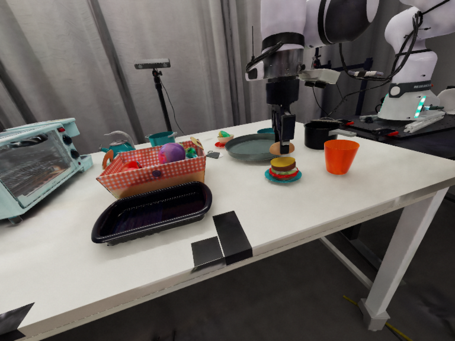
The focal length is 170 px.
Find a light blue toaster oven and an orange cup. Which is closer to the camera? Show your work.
Light blue toaster oven: at (48, 147), depth ≈ 55.5 cm
Orange cup: at (340, 151), depth ≈ 43.1 cm
Compare the depths: 43.1 < 55.5
Closer to the camera: orange cup
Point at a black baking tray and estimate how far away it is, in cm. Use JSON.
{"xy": [191, 204], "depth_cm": 43.1}
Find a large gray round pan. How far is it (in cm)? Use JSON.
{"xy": [243, 151], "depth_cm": 69.7}
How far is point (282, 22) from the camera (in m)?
0.325
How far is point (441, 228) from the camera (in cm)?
115.8
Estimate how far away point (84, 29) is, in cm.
115.5
